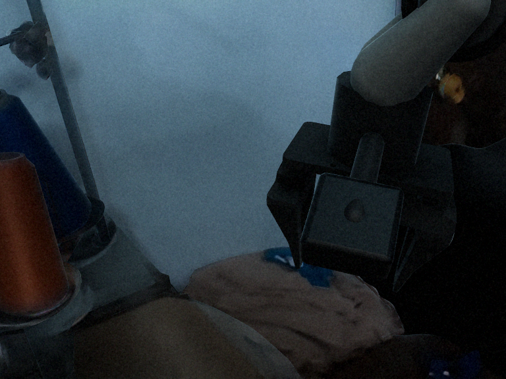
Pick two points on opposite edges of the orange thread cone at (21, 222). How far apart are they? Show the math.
Real size ≈ 18.1 cm
Endpoints: (11, 152), (34, 313)
Apparent size = √((34 - 11)² + (313 - 152)²) = 163 px
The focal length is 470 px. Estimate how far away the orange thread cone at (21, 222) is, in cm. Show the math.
Distance from the camera = focal length · real size / apparent size = 470 · 18.1 / 163 = 52.2 cm
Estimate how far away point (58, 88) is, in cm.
65.0
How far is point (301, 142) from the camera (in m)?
0.297
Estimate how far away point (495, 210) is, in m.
0.968
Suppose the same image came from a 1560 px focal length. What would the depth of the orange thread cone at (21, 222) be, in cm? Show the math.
Distance from the camera = focal length · real size / apparent size = 1560 · 18.1 / 163 = 173.2 cm
